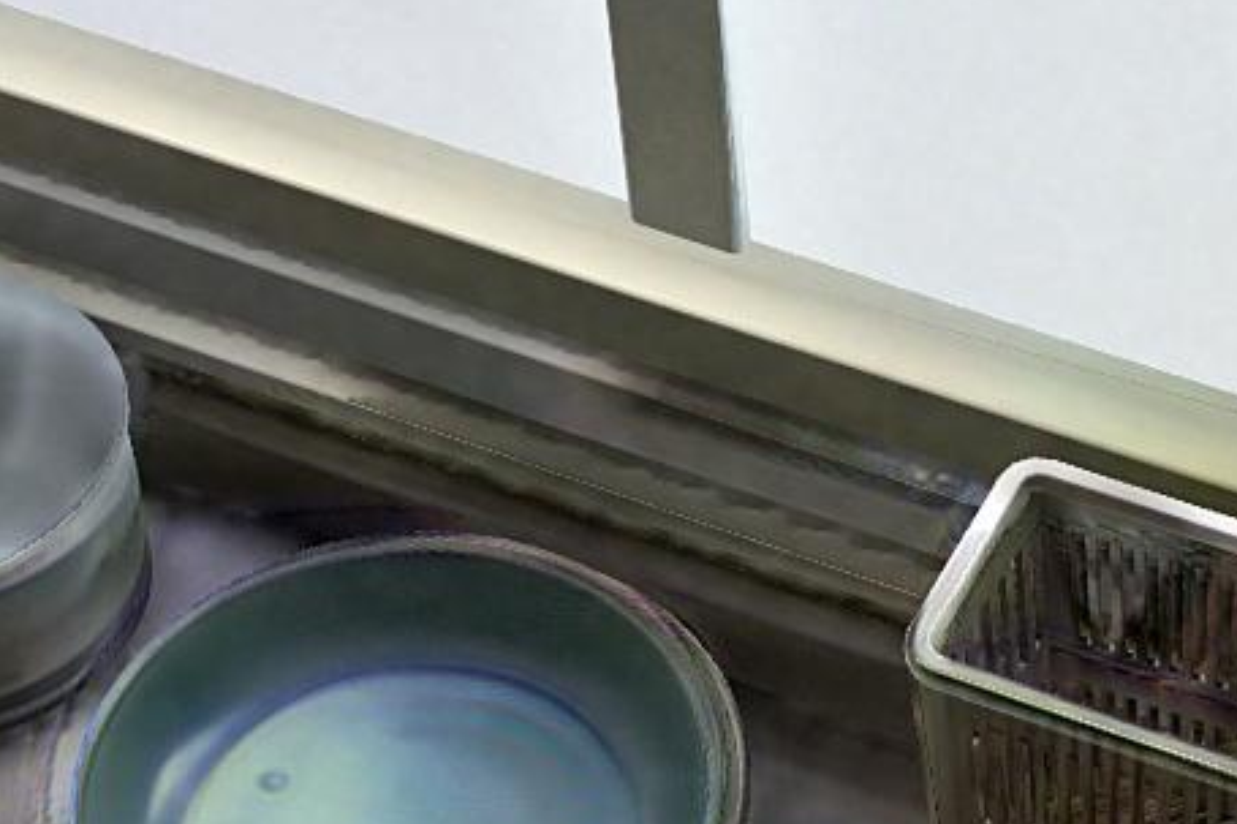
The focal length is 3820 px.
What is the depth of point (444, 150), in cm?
122.8
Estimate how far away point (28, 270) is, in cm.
128.0
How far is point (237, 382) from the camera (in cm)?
125.8
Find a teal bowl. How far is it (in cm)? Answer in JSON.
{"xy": [458, 765], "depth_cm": 120.0}
